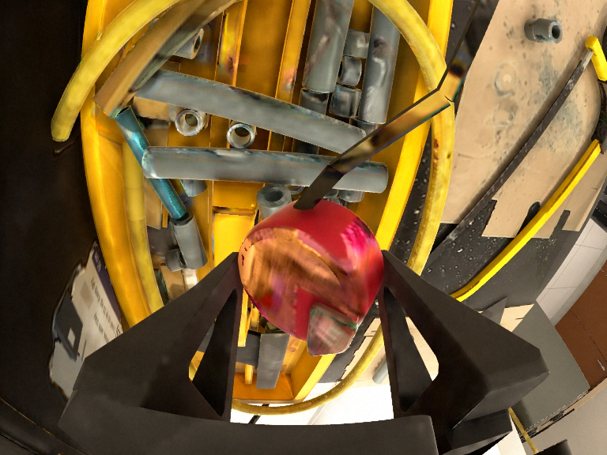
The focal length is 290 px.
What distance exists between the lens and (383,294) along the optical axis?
0.352ft

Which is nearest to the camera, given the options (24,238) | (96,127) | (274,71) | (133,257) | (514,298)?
(24,238)

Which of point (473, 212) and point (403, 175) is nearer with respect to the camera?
point (403, 175)

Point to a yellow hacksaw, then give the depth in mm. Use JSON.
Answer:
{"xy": [544, 214], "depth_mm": 248}

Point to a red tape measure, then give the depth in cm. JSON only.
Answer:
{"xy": [319, 252], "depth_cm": 8.8}

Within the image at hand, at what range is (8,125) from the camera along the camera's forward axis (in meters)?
0.08

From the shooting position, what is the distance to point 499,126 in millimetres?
200

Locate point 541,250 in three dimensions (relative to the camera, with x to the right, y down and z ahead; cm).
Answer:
(32.6, 3.2, 30.6)

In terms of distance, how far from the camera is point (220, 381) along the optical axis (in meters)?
0.09

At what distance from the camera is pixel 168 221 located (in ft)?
0.72

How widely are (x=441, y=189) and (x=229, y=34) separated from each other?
0.514ft

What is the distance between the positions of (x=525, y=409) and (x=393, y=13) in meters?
1.21

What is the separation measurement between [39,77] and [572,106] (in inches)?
16.61

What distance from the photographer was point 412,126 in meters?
0.07

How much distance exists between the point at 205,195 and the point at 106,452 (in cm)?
19.4

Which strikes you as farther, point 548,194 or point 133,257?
point 548,194

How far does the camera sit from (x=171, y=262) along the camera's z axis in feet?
0.73

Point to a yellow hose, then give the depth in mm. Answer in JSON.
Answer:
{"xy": [124, 28], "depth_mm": 93}

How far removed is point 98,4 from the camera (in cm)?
9.2

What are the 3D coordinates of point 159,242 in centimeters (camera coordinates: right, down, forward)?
(-12.4, 1.3, 23.1)
